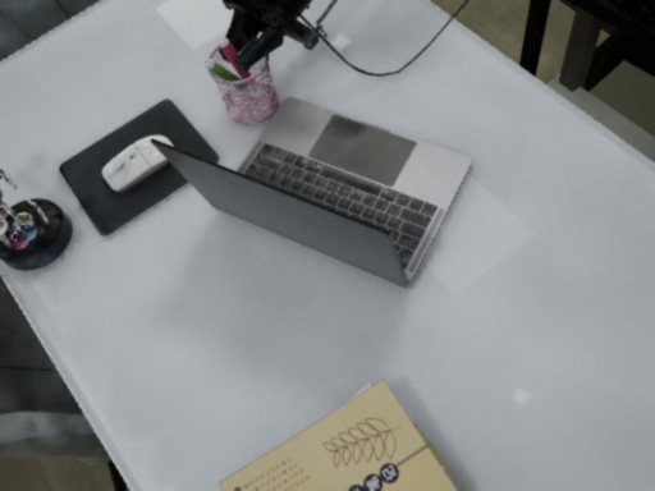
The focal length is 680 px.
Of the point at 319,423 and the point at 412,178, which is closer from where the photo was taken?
the point at 319,423

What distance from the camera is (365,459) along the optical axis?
27.29 inches

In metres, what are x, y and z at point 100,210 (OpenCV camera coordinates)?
(-0.321, -0.050, 0.960)

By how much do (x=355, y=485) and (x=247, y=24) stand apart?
0.61 metres

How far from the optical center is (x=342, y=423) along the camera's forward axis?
712 mm

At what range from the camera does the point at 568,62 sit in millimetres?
1410

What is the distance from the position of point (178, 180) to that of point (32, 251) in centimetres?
21.7

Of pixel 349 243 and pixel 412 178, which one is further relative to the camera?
pixel 412 178

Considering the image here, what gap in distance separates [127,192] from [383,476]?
542mm

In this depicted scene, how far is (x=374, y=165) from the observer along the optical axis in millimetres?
928

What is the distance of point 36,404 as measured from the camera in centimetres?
105.7

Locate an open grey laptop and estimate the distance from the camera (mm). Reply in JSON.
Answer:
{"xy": [397, 197], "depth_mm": 900}

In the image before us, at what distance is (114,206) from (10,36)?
665mm

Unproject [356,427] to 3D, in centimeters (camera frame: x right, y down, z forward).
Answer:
(3.0, 19.0, 70.8)

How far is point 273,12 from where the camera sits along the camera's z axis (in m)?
0.90

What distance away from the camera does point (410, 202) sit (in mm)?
894

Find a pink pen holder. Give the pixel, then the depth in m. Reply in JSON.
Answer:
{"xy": [241, 114], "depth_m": 1.011}

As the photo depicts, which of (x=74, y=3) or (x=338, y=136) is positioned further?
(x=74, y=3)

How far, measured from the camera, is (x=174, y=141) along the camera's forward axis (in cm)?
100.3
